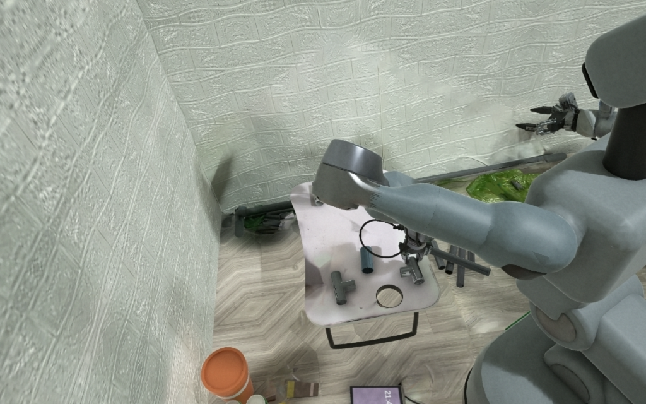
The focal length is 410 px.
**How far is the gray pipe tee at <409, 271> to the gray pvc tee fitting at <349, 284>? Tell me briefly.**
It's about 18 cm.

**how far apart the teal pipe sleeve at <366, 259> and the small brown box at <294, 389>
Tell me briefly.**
I get 47 cm.

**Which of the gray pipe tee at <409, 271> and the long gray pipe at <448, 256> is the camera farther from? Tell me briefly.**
The long gray pipe.

